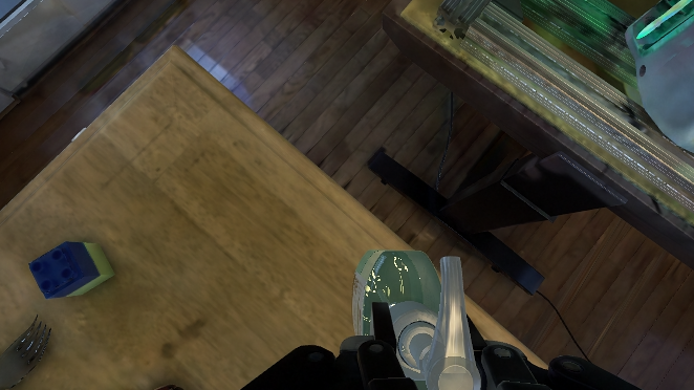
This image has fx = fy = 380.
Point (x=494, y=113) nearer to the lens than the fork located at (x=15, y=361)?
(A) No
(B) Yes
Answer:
(A) No
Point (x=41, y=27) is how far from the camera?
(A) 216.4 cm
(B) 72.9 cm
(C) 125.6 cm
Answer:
(C) 125.6 cm
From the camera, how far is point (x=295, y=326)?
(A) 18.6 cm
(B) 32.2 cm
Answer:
(B) 32.2 cm
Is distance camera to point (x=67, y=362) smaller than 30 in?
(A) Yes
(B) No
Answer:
(A) Yes
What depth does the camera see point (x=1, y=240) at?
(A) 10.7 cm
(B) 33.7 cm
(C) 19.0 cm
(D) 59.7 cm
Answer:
(B) 33.7 cm
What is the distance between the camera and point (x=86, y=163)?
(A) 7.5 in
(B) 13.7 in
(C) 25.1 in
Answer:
(B) 13.7 in
